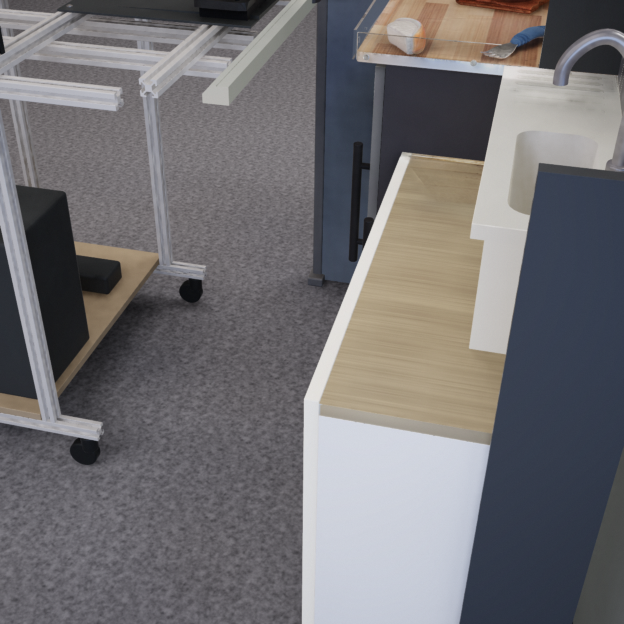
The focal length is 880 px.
[INFO] the fork at (518, 40) vs the point at (186, 467) nearer camera: The fork at (518, 40)
[INFO] the point at (332, 297) vs the point at (404, 591) nearer camera: The point at (404, 591)
[INFO] the point at (294, 101) vs the point at (274, 609) nearer camera: The point at (274, 609)
[INFO] the point at (128, 420) vs the point at (61, 621) nearer camera: The point at (61, 621)
[INFO] d(the fork at (518, 40), the point at (274, 609)): 74.0 centimeters
[INFO] Euclidean the point at (128, 420)–the point at (404, 591): 71.0 centimeters
